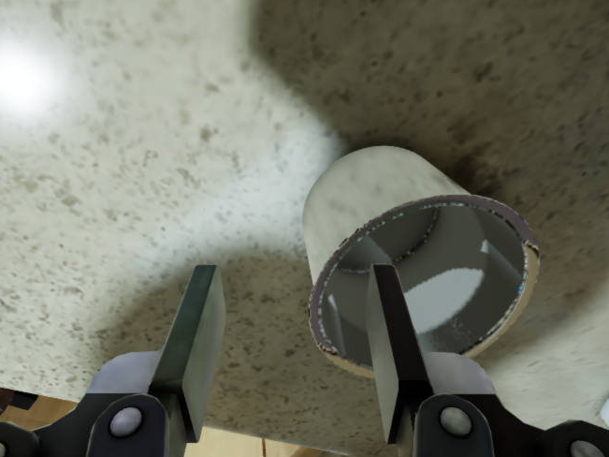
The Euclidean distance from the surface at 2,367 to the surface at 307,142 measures 24.8 centimeters.
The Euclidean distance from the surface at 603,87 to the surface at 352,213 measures 17.3 centimeters.
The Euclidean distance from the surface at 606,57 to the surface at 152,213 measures 26.1 centimeters.
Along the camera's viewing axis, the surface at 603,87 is 21.7 centimeters out.
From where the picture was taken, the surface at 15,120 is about 18.2 centimeters away.
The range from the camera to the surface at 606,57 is 20.8 centimeters.
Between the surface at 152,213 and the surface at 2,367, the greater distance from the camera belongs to the surface at 2,367.
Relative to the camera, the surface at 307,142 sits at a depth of 20.8 centimeters.
